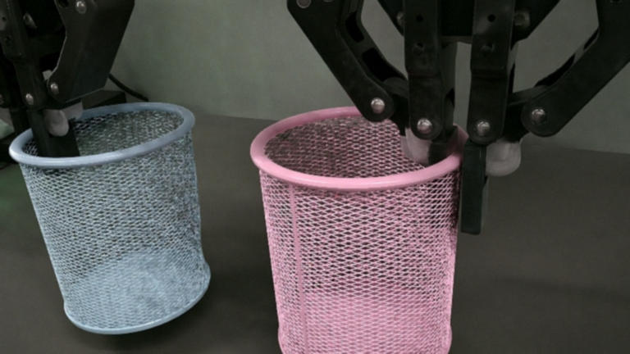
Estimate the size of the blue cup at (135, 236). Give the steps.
Real size ≈ 12.7 cm
Endpoints: (92, 108), (165, 322)
Apparent size = √((165 - 92)² + (322 - 108)²) = 226 px
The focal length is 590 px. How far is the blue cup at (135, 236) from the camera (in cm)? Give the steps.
Distance from the camera = focal length · real size / apparent size = 590 · 12.7 / 226 = 33.2 cm
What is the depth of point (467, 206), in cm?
22.5
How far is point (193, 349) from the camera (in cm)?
32.8
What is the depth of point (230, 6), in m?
0.640
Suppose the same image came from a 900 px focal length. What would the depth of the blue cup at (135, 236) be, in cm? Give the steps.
Distance from the camera = focal length · real size / apparent size = 900 · 12.7 / 226 = 50.6 cm
